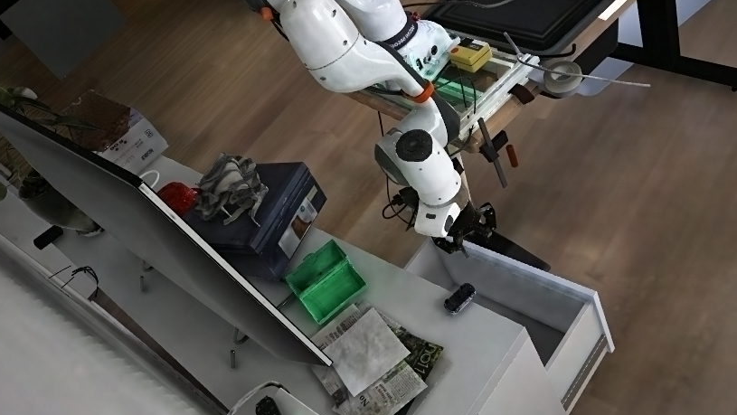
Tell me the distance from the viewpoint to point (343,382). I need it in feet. approximately 4.0 ft
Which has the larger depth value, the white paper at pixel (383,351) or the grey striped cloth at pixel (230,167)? the grey striped cloth
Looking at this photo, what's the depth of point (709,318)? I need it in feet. approximately 5.3 ft
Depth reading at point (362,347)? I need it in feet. approximately 4.0 ft
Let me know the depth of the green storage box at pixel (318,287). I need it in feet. approximately 4.5 ft
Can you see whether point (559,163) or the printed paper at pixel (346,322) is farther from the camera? point (559,163)
